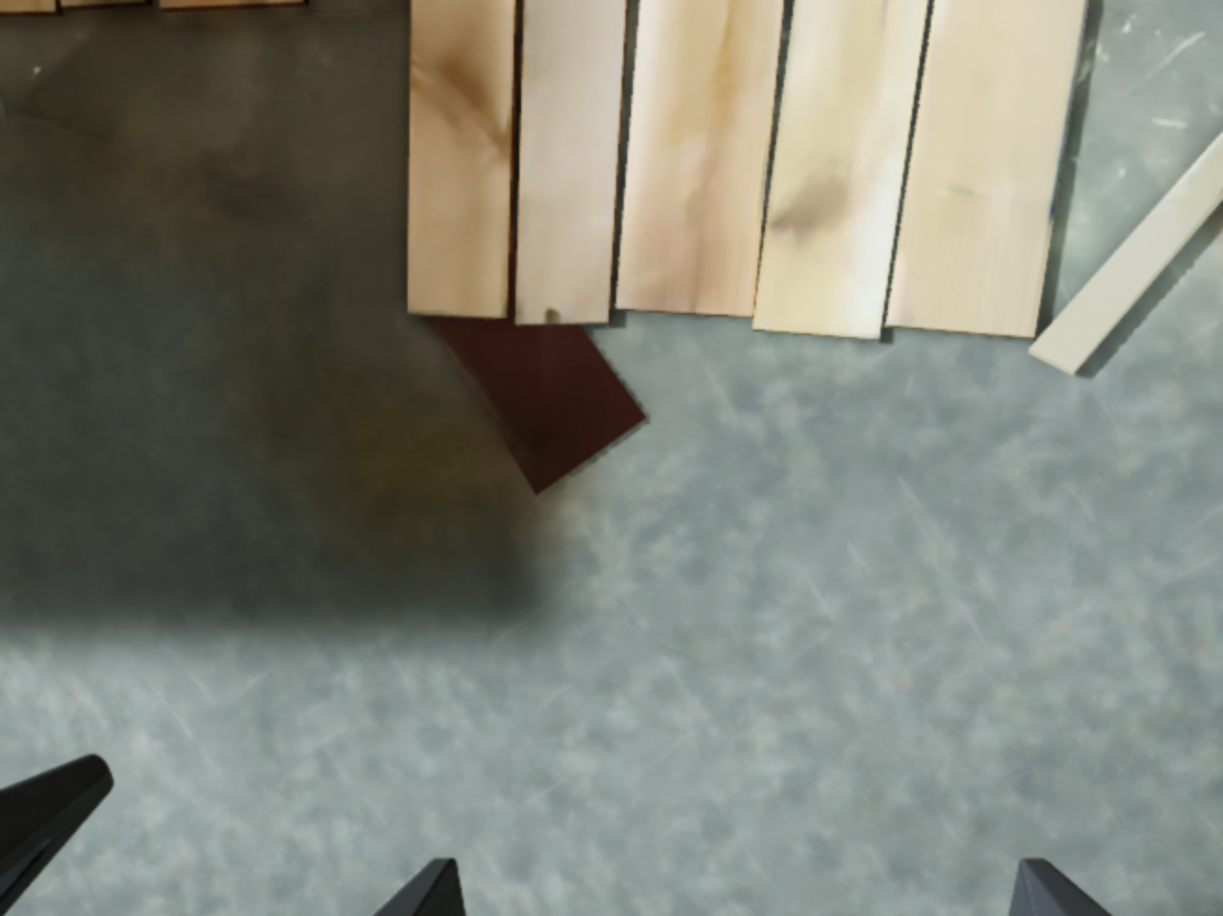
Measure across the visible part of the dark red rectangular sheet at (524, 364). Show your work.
True span ≈ 6.5 cm
Endpoints: (478, 398), (580, 325)
Span in pixels = √((580 - 478)² + (398 - 325)²) = 125 px
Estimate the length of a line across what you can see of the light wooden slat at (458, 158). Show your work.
True span ≈ 5.5 cm
Endpoints: (409, 157), (515, 160)
Span in pixels = √((515 - 409)² + (160 - 157)²) = 106 px
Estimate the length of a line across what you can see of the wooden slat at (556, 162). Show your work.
True span ≈ 5.1 cm
Endpoints: (519, 161), (619, 164)
Span in pixels = √((619 - 519)² + (164 - 161)²) = 100 px
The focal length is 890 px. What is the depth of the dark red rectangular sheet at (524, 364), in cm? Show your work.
Distance from the camera = focal length × true span / span in pixels = 890 × 6.5 / 125 = 46.3 cm
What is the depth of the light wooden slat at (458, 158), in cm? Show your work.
Distance from the camera = focal length × true span / span in pixels = 890 × 5.5 / 106 = 46.2 cm
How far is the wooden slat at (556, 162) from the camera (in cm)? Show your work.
Distance from the camera = focal length × true span / span in pixels = 890 × 5.1 / 100 = 45.4 cm
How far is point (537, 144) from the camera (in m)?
0.440
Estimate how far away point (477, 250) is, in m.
0.448
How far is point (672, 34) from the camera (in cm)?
42.7
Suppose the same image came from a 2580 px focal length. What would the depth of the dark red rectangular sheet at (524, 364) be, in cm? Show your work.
Distance from the camera = focal length × true span / span in pixels = 2580 × 6.5 / 125 = 134.2 cm
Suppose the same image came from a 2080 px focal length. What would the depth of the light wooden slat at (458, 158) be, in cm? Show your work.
Distance from the camera = focal length × true span / span in pixels = 2080 × 5.5 / 106 = 107.9 cm
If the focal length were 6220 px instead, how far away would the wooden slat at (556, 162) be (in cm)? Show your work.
Distance from the camera = focal length × true span / span in pixels = 6220 × 5.1 / 100 = 317.2 cm
